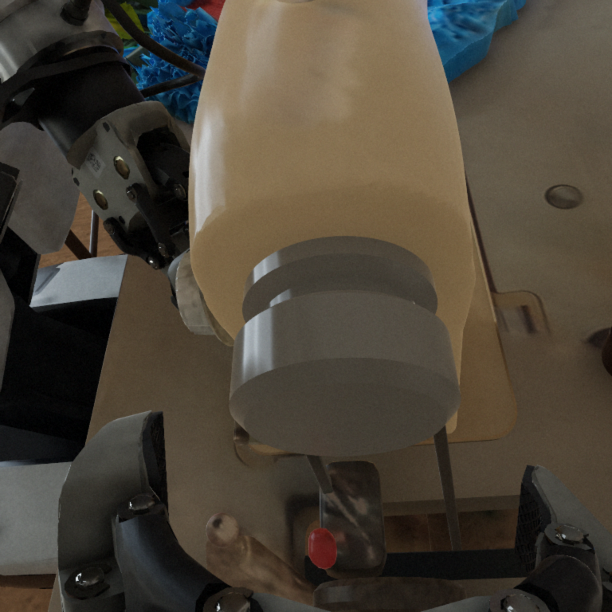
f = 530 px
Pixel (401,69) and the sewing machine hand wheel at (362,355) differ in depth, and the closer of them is the sewing machine hand wheel at (362,355).
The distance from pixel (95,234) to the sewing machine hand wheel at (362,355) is 51.3 inches.
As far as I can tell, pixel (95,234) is 51.6 inches from the camera.
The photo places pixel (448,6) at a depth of 21.0 inches.
